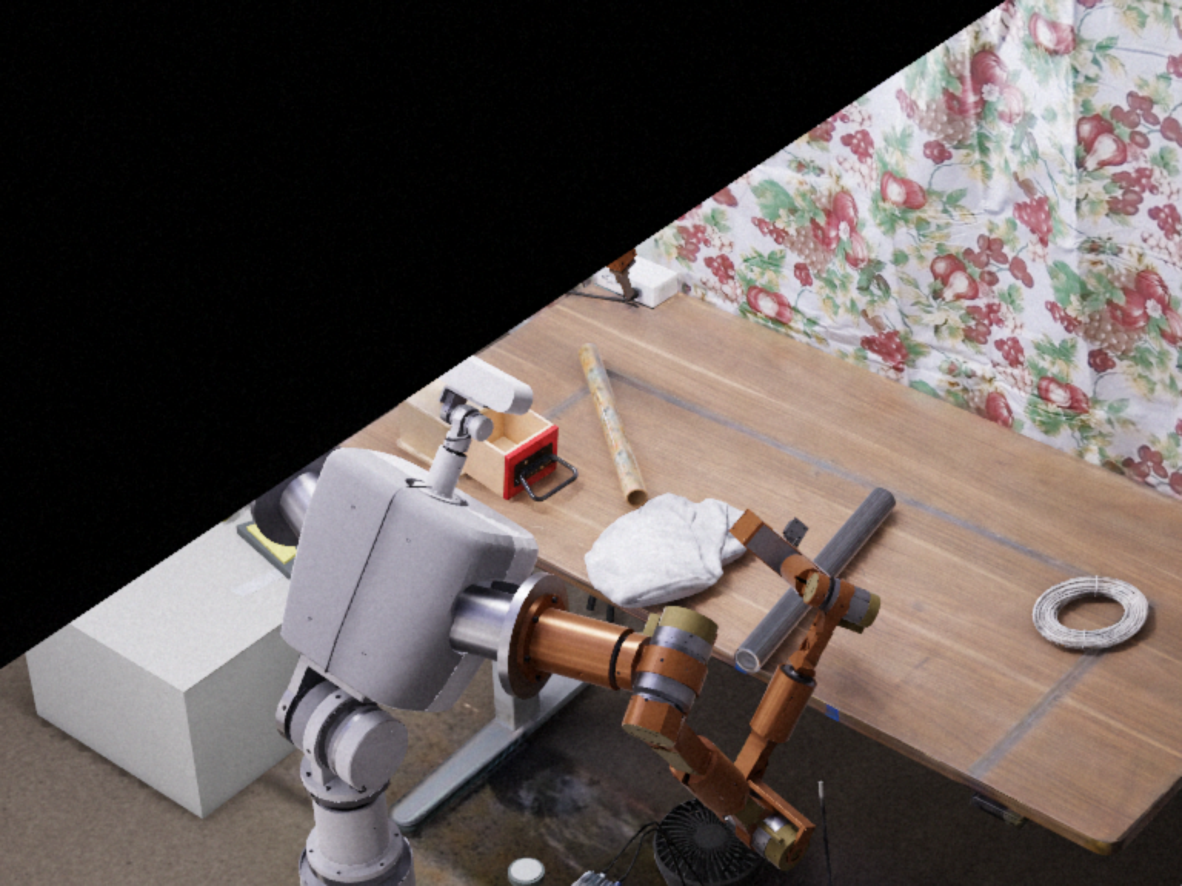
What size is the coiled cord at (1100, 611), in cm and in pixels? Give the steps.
Physical size ≈ 17.2 cm
Edges: (1032, 618), (1147, 607)
Apparent size = √((1147 − 1032)² + (618 − 607)²) = 116 px
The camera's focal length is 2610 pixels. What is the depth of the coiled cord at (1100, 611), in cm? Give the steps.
Depth = focal length × physical size ÷ apparent size = 2610 × 17.2 ÷ 116 = 387.0 cm
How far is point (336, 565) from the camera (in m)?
3.478
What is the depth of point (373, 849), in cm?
363.2
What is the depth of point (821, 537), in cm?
408.6
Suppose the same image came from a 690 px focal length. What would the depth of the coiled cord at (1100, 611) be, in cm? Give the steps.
Depth = focal length × physical size ÷ apparent size = 690 × 17.2 ÷ 116 = 102.3 cm
